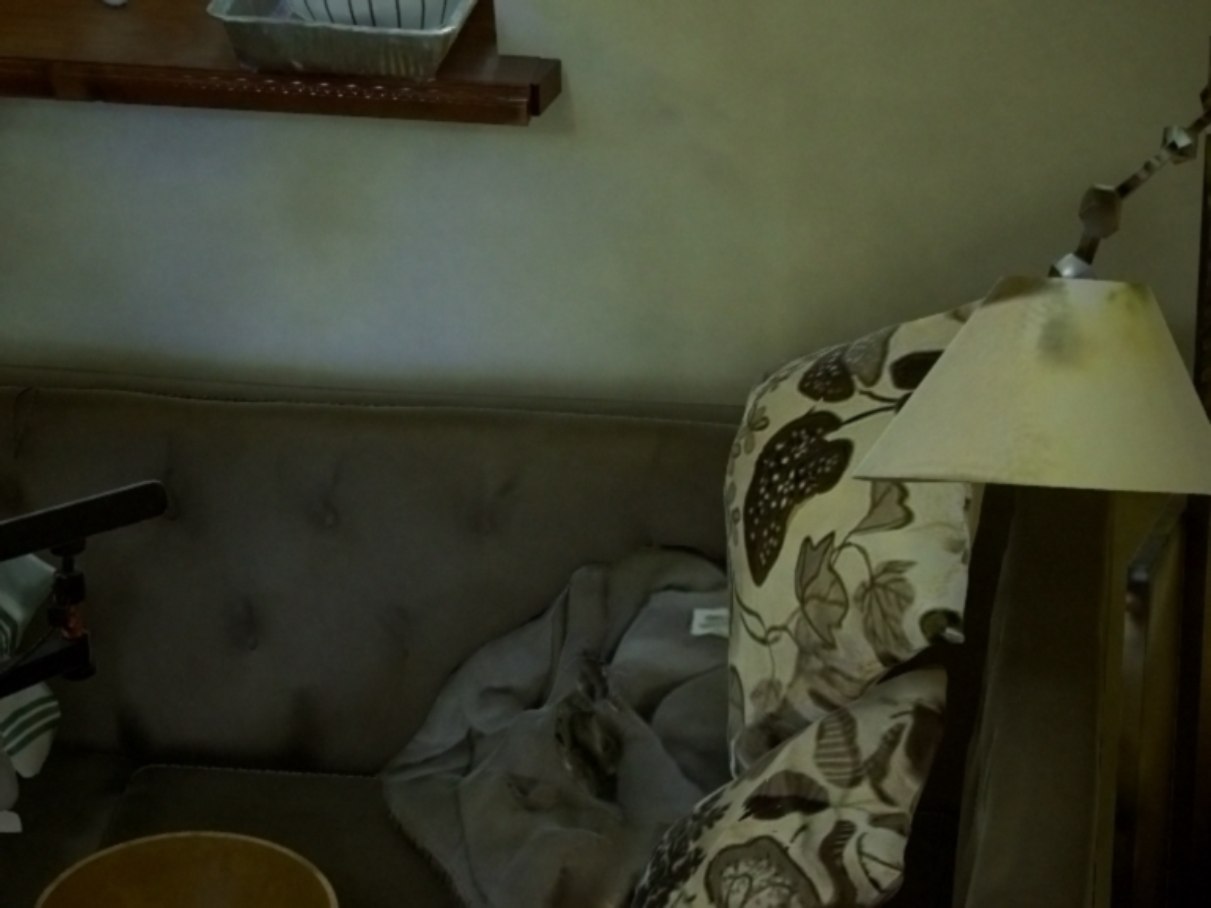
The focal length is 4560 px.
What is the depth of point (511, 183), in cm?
446.9
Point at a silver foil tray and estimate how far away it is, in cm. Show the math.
Pixel: (355, 46)
Edge pixels: (230, 41), (453, 41)
Span in pixels = 453 - 230 = 223 px
Real span: about 21.3 cm
Distance from the camera = focal length * real span / span in pixels = 4560 * 21.3 / 223 = 435.6 cm
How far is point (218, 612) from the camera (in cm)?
451.6
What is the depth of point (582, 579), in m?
4.414
